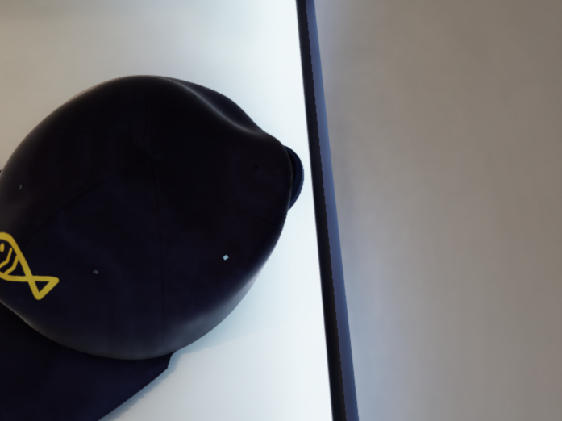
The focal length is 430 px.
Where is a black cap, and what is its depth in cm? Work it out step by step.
Location: (201, 174)
Opposite edges: (1, 169), (167, 365)
Size in the image = √((167 - 1)² + (365 - 169)²) = 257 px
Actual size ≈ 14.6 cm
Depth = focal length × actual size / size in the image = 430 × 14.6 / 257 = 24.4 cm
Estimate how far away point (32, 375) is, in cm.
22.9
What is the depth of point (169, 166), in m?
0.219
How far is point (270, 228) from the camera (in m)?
0.237
